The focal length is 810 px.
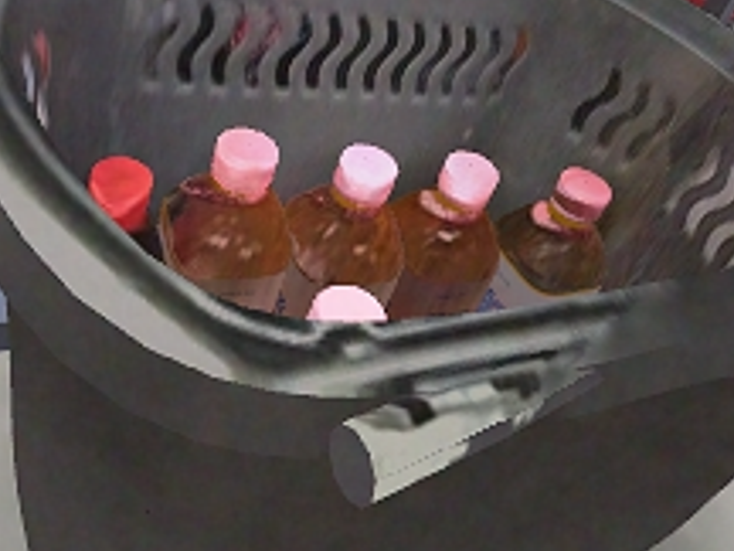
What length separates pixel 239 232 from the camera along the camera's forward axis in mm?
491

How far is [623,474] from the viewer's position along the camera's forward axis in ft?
1.398

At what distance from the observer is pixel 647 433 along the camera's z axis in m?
0.383

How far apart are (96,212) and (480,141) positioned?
1.512 feet

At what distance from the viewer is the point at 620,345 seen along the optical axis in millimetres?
249

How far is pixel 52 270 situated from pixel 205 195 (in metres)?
0.286

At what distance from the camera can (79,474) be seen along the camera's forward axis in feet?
1.051

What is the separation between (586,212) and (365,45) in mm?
194

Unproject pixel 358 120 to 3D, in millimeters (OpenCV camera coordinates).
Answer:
(-5, -116, 583)

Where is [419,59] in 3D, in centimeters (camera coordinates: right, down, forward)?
(3.9, -15.8, 56.8)

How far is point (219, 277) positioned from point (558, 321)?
29.4 cm

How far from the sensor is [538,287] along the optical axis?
584 millimetres

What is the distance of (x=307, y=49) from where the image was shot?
1.725 ft

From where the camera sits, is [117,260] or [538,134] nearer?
[117,260]

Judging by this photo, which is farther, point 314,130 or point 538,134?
point 538,134

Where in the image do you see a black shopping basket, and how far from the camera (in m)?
(158, 488), 0.286 m

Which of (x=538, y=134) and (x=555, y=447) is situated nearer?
(x=555, y=447)

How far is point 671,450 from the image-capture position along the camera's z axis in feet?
1.379
